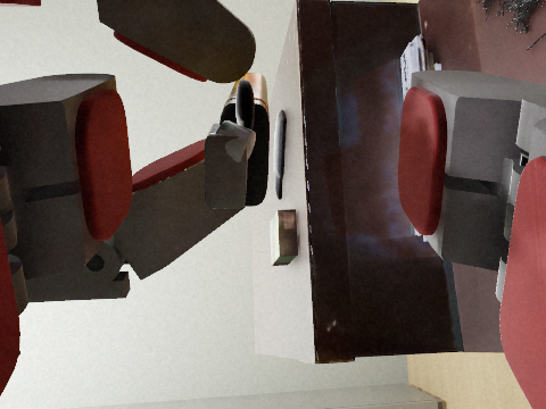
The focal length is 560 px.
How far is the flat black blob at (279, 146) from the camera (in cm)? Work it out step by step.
Actual size ≈ 13.5 cm
Edges: (277, 197), (281, 109)
Size in pixels = √((281 − 277)² + (197 − 109)²) = 88 px
Distance from the camera = focal length × actual size / size in pixels = 560 × 13.5 / 88 = 85.9 cm
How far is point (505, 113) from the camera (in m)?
0.102
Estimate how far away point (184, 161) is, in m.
0.174
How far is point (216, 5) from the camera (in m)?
0.159
